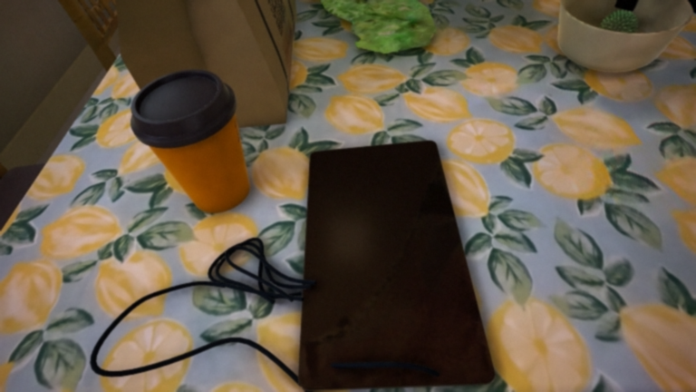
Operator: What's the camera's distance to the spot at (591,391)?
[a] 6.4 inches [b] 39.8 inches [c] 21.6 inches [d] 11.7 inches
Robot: [d] 11.7 inches
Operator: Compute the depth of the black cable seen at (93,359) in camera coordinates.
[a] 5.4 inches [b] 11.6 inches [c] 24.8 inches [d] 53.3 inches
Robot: [b] 11.6 inches
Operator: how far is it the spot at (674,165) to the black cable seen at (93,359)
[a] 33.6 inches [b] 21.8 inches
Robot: [b] 21.8 inches
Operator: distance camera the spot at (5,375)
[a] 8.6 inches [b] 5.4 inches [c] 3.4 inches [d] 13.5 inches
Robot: [d] 13.5 inches
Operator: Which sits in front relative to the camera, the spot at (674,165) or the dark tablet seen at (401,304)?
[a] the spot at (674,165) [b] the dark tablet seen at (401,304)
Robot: [b] the dark tablet seen at (401,304)
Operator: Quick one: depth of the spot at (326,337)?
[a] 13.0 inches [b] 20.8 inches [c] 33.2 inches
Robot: [a] 13.0 inches
